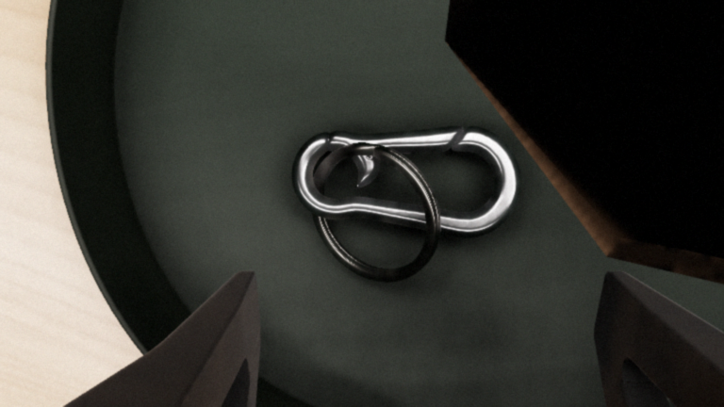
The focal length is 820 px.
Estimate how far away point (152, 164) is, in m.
0.183
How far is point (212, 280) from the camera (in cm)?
18.4
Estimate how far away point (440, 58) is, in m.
0.175
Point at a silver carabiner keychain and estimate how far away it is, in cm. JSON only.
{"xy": [478, 224], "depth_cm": 16.8}
